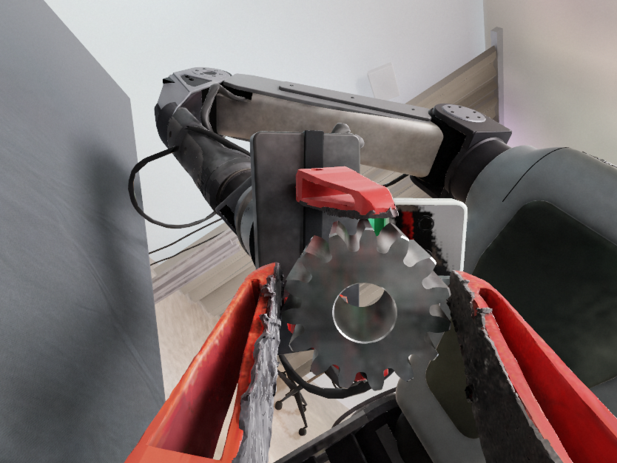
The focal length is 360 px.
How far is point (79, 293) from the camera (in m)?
0.335
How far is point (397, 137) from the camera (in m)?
0.484
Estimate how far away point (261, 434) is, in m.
0.064
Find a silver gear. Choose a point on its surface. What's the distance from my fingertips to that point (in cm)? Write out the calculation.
Where the fingertips would meet: pixel (368, 287), depth ~ 10.4 cm
Silver gear: pixel (404, 273), depth ~ 8.7 cm
Forward = object depth - fingertip depth = 8.7 - 10.4 = -1.7 cm
Right of the fingertips ~ 0.6 cm
Down from the fingertips ~ -0.6 cm
Straight-line distance = sqrt(forward**2 + right**2 + down**2) = sqrt((-1.7)**2 + 0.6**2 + (-0.6)**2) = 1.9 cm
